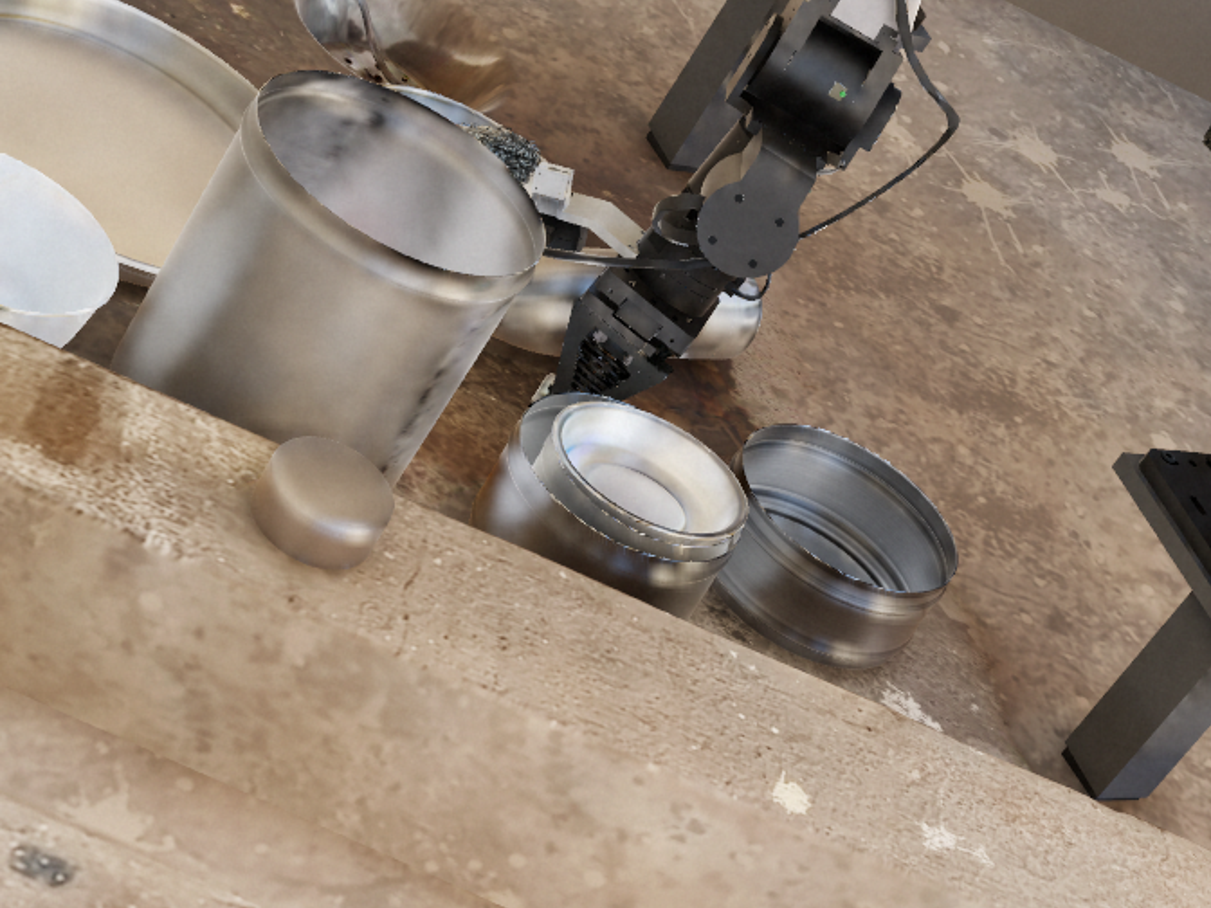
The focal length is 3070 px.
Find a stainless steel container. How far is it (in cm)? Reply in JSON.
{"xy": [862, 588], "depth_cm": 174.2}
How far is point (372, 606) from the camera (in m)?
1.481
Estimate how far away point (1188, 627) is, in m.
1.750
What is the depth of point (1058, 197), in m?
2.434
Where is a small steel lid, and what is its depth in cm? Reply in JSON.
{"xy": [309, 503], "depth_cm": 147.0}
